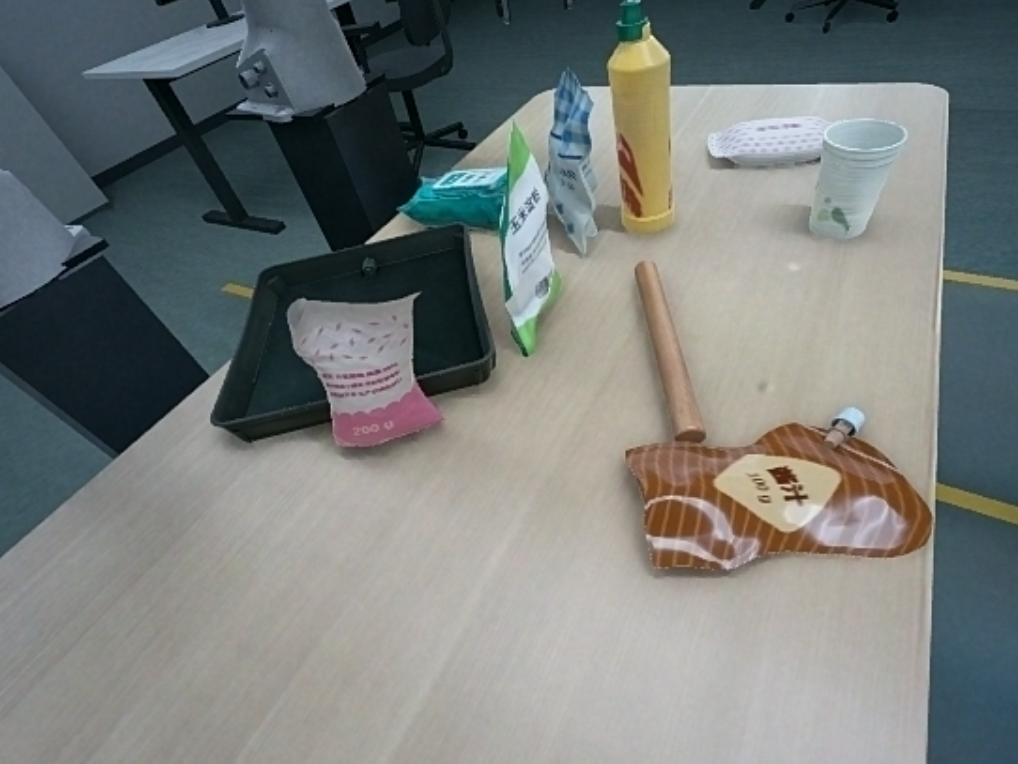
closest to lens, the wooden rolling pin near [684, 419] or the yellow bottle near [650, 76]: the wooden rolling pin
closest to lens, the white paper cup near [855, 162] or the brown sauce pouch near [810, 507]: the brown sauce pouch
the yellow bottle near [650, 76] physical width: 60 mm
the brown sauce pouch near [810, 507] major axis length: 189 mm
